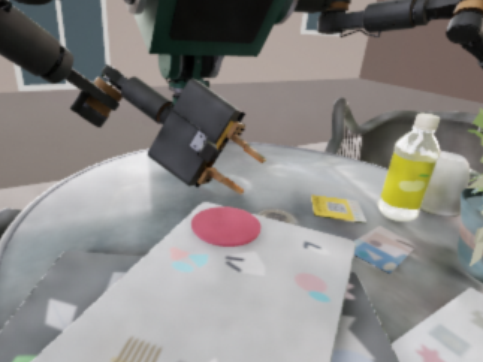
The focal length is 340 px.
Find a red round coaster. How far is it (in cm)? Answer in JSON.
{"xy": [242, 226], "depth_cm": 43.2}
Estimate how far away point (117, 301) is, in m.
0.315
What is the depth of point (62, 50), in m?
0.494
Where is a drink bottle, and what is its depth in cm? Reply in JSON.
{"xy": [410, 162], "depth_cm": 52.7}
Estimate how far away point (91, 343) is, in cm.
27.3
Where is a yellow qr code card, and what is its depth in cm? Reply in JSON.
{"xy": [335, 211], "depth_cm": 58.9}
